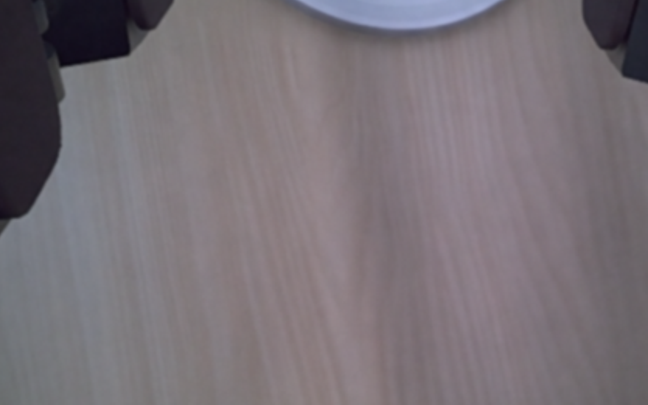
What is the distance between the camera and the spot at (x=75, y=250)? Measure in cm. 31.8 cm
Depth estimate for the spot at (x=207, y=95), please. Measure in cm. 32.4 cm
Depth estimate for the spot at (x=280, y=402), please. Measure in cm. 32.9 cm
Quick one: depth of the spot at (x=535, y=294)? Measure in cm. 34.4 cm
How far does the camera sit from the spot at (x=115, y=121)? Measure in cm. 31.9 cm
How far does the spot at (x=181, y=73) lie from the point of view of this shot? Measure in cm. 32.2 cm
